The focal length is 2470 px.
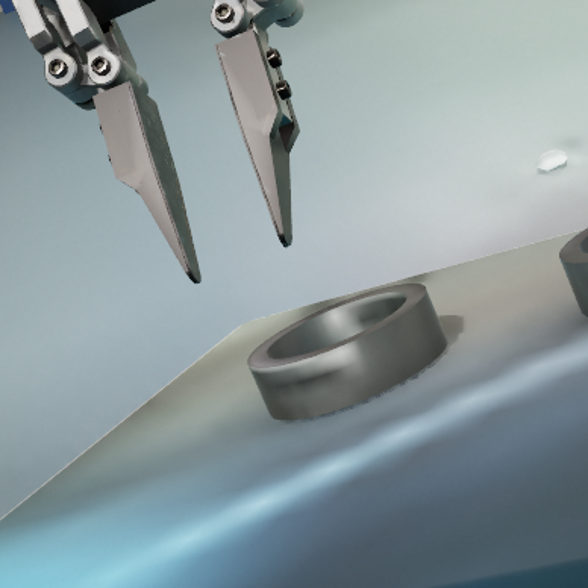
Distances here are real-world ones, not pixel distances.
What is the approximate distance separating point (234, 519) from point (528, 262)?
0.165 metres

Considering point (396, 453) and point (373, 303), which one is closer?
point (396, 453)

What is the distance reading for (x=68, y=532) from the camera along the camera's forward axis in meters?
0.645

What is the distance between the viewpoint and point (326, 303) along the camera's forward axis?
781 mm

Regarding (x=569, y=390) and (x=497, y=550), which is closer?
(x=497, y=550)

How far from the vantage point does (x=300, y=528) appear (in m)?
0.566

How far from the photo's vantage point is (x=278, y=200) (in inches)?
26.78

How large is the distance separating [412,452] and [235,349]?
192mm

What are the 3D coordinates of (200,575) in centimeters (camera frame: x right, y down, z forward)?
(-2.1, 6.4, 56.3)

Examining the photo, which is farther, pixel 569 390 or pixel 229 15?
pixel 229 15

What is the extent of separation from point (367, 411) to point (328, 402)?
0.015m

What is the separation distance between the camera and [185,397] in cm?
73.7

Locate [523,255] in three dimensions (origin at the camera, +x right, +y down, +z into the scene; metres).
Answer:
(0.068, -0.011, 0.734)

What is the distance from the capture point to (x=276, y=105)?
2.239 ft

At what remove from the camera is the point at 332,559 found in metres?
0.534

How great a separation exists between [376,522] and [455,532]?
3.3 centimetres

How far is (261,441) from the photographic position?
2.142 feet

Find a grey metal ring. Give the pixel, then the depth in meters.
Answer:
(349,364), 0.646 meters
